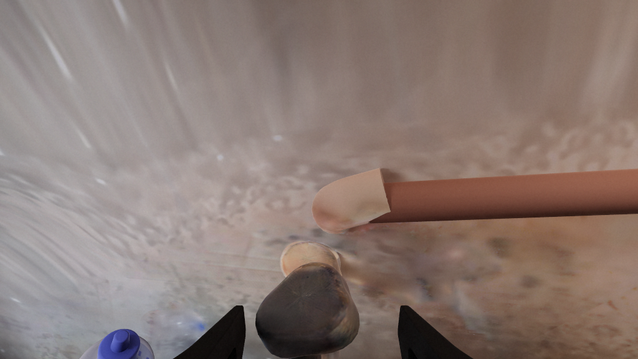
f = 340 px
[INFO] depth order pixel (x=197, y=345) vs pixel (x=298, y=306) - farther: pixel (x=298, y=306)
[INFO] lens-to-tap handle near (x=282, y=320) distance: 11.7 cm
[INFO] proximity winner pixel (x=421, y=329) vs pixel (x=103, y=350): pixel (x=421, y=329)
[INFO] pixel (x=616, y=203) range from camera: 18.0 cm
[INFO] lens-to-pixel (x=611, y=199) distance: 18.0 cm
[INFO] pixel (x=620, y=198) depth estimate: 17.9 cm
